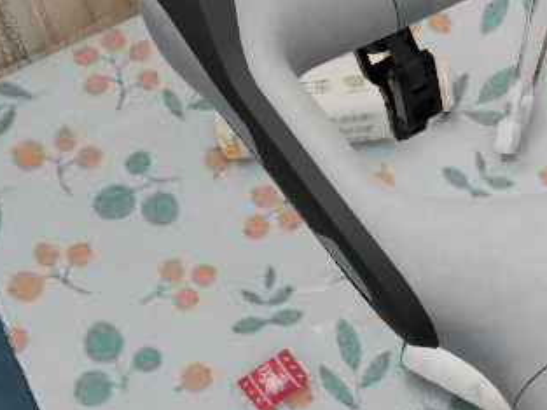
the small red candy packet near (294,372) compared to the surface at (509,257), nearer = The surface at (509,257).
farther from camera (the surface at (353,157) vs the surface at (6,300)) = The surface at (6,300).
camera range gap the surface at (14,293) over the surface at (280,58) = 2.8 ft.
